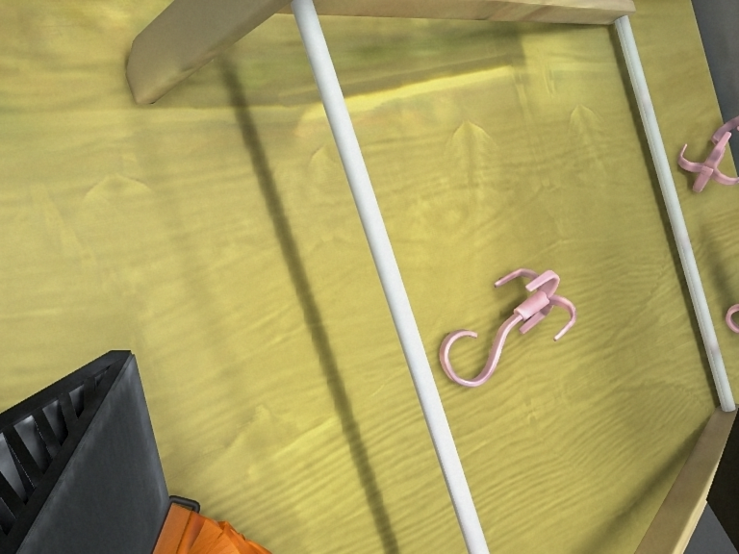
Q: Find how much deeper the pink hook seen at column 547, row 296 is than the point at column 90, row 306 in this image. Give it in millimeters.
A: About 142 mm
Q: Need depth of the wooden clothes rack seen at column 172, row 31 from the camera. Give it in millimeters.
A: About 324 mm
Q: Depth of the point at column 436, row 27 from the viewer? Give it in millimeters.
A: About 505 mm
